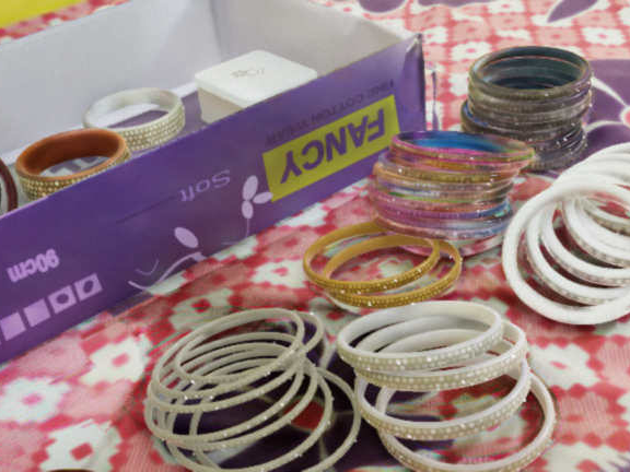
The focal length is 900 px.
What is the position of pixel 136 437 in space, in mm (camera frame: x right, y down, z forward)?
(-70, 79, 355)

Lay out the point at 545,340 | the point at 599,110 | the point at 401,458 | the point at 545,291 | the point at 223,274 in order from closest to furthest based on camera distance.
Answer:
1. the point at 401,458
2. the point at 545,340
3. the point at 545,291
4. the point at 223,274
5. the point at 599,110

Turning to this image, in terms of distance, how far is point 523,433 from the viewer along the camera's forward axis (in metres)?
0.333

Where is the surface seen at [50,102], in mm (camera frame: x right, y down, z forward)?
(-170, -86, 583)

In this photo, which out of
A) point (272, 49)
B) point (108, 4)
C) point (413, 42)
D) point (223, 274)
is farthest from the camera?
point (108, 4)

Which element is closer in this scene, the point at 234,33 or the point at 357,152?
the point at 357,152

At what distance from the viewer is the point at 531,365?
0.365 meters

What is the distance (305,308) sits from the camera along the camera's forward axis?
16.17 inches

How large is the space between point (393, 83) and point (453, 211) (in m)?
0.113

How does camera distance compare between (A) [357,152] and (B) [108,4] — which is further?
(B) [108,4]

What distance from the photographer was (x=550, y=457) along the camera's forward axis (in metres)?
0.321

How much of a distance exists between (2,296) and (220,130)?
0.123m

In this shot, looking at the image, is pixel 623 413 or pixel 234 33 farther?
pixel 234 33

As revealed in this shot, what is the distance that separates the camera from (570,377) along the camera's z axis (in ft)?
1.172

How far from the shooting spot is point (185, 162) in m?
0.422

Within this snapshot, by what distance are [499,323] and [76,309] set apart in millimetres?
192

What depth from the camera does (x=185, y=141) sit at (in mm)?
418

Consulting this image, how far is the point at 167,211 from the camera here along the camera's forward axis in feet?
1.399

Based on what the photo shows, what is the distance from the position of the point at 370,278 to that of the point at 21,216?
0.520 feet

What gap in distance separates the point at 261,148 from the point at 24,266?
128 millimetres

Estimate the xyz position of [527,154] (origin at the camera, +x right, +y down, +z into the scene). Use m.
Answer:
(0.098, -0.037, 0.411)

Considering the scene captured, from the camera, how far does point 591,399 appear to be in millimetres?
345
